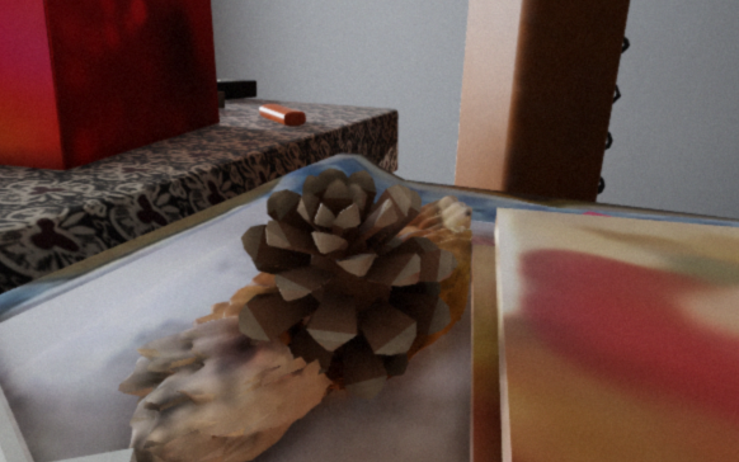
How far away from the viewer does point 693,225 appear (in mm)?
157

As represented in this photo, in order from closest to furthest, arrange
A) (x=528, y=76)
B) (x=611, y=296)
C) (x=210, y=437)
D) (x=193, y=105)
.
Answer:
(x=210, y=437) → (x=611, y=296) → (x=193, y=105) → (x=528, y=76)

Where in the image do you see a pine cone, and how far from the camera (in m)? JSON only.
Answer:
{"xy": [361, 310], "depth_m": 0.096}

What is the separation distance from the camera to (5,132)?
26.6cm

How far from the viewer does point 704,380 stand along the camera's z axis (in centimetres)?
8.0

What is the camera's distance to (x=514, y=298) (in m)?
0.10

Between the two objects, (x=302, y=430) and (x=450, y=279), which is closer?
(x=302, y=430)

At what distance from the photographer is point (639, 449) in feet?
0.21

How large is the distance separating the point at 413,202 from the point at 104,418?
6.8 centimetres

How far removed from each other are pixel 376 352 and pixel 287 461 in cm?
2.2

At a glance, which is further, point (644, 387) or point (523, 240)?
point (523, 240)

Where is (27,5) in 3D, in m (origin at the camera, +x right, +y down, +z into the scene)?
(-0.168, -0.111, 0.248)

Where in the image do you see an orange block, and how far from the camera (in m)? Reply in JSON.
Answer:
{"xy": [278, 113], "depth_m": 0.442}

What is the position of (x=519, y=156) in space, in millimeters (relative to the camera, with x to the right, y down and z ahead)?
(173, -86, 597)

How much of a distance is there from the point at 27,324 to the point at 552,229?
0.14 meters

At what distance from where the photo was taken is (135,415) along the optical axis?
3.17 inches

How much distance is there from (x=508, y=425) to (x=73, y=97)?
27.9 centimetres

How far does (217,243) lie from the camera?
17.3 centimetres

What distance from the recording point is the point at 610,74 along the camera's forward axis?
1.963 ft
